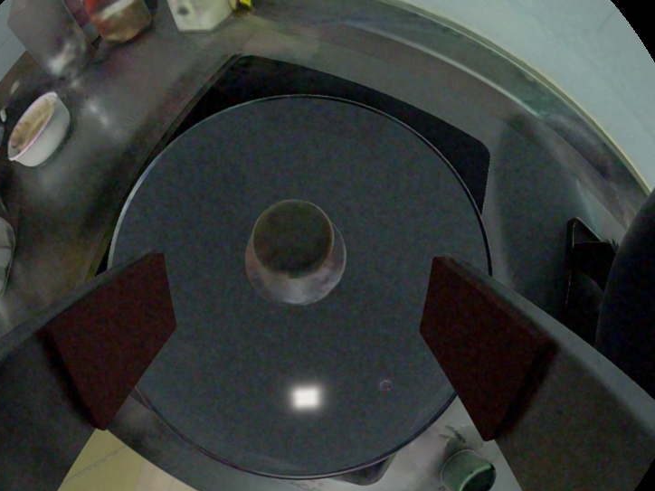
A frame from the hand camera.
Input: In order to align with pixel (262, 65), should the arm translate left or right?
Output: left
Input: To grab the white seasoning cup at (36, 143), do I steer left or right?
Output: left
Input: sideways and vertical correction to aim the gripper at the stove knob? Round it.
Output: right by 13 cm / down by 18 cm
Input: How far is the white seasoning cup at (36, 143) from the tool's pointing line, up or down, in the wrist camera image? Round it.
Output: up by 11 cm
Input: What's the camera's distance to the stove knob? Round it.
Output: approx. 14 cm
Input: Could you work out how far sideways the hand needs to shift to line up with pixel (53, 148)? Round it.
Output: left by 34 cm
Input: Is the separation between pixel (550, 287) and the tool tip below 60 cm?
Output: yep
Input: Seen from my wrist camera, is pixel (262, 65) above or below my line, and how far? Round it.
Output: up by 16 cm
